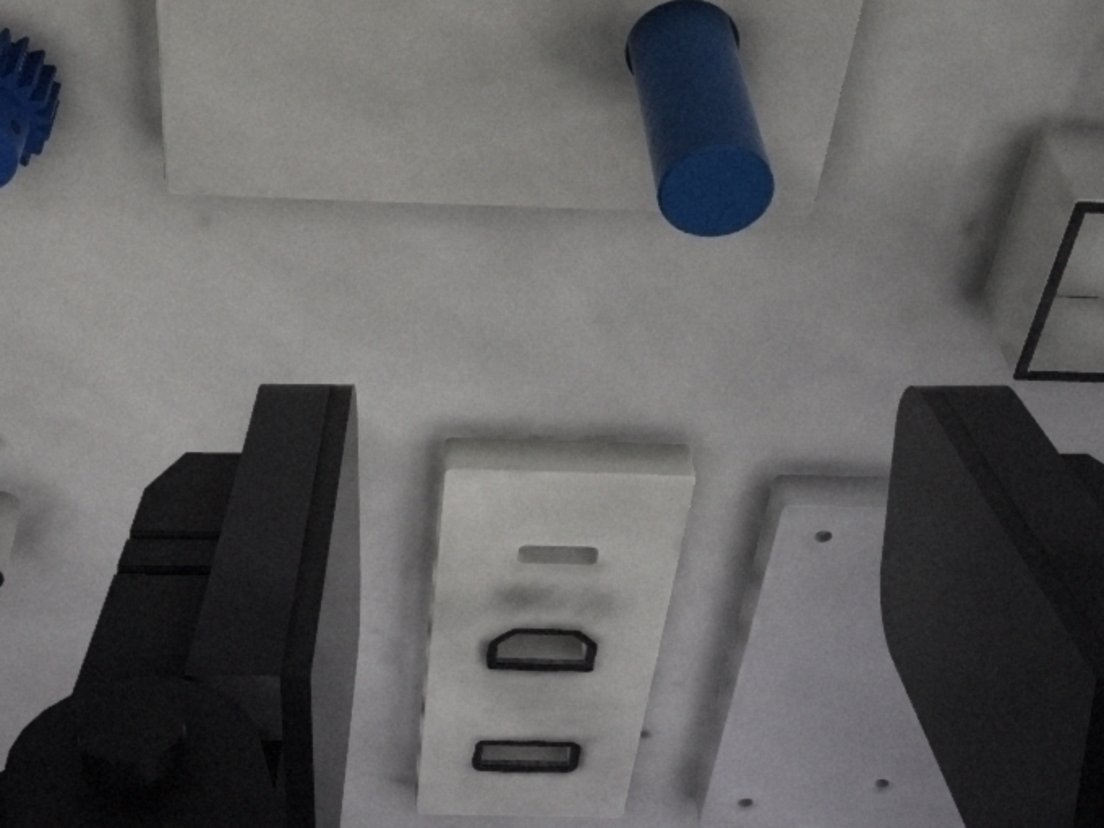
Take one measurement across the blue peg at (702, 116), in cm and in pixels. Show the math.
Real size ≈ 1.5 cm
Opposite edges: (645, 131), (752, 104)
Size in pixels = √((752 - 645)² + (131 - 104)²) = 110 px
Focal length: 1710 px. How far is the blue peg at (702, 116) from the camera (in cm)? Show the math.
Distance from the camera = focal length × real size / size in pixels = 1710 × 1.5 / 110 = 23.3 cm
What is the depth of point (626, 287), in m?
0.302
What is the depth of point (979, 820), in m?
0.107
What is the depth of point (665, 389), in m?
0.318
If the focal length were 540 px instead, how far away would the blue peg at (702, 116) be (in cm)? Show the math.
Distance from the camera = focal length × real size / size in pixels = 540 × 1.5 / 110 = 7.4 cm
